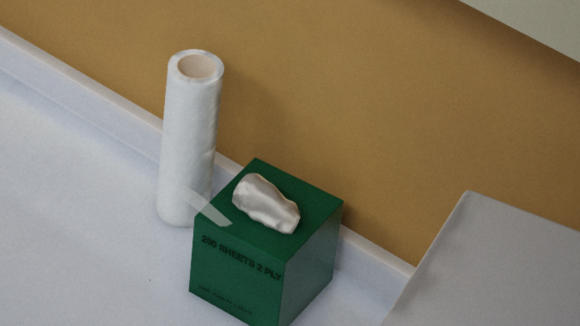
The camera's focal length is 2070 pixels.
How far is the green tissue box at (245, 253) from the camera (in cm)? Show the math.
Real size ≈ 16.1 cm
Edge pixels: (219, 308), (286, 172)
Size in the image = √((286 − 219)² + (308 − 172)²) = 152 px
Depth = focal length × real size / size in the image = 2070 × 16.1 / 152 = 219.3 cm
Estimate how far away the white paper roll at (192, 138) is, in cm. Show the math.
Real size ≈ 5.9 cm
Edge pixels: (161, 136), (216, 141)
Size in the image = √((216 − 161)² + (141 − 136)²) = 55 px
Depth = focal length × real size / size in the image = 2070 × 5.9 / 55 = 222.1 cm
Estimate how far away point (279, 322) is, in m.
2.170
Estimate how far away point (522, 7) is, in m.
1.512
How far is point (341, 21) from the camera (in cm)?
209.8
